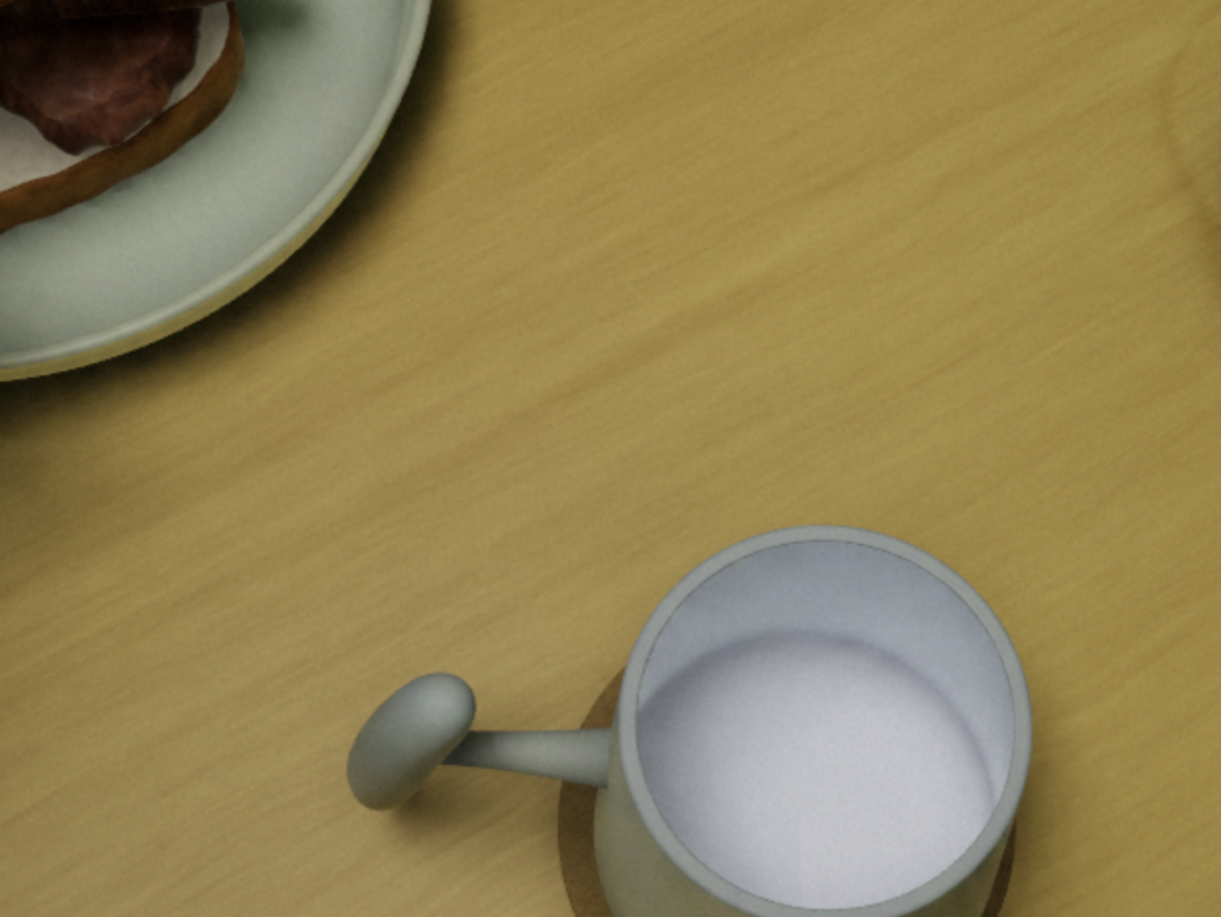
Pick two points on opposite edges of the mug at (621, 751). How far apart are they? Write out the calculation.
Physical size: about 13.4 cm
Edges: (349, 751), (1031, 751)
Size in the image = 1031 - 349 = 682 px
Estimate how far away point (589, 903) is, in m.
0.532
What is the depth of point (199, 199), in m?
0.585
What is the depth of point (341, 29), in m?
0.604
